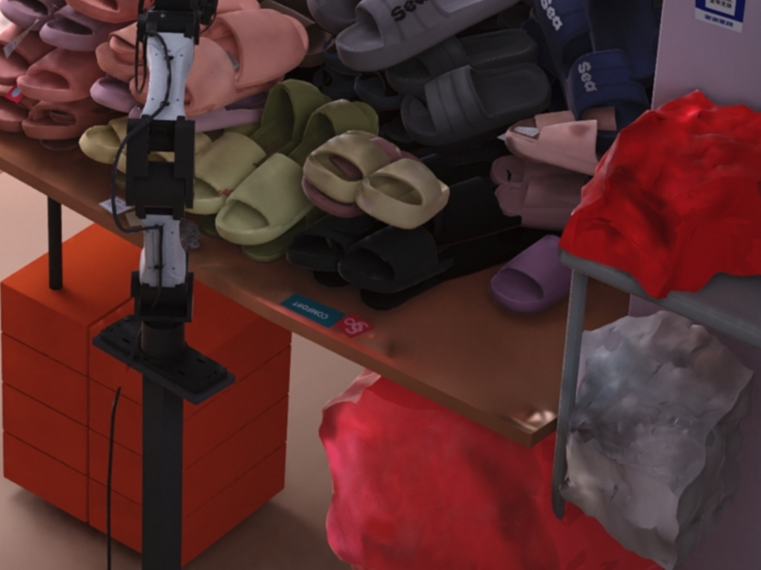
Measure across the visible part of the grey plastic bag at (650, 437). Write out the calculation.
Actual span: about 24.0 cm
Edges: (567, 424), (740, 452)
Span in the image = sqrt((740 - 567)^2 + (452 - 424)^2) = 175 px
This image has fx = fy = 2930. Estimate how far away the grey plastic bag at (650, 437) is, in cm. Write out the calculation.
Depth = focal length * actual span / span in the image = 2930 * 24.0 / 175 = 401.8 cm
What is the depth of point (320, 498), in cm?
518.4
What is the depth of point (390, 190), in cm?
426.1
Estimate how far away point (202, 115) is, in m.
4.472
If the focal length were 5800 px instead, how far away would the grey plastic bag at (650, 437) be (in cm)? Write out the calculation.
Depth = focal length * actual span / span in the image = 5800 * 24.0 / 175 = 795.4 cm
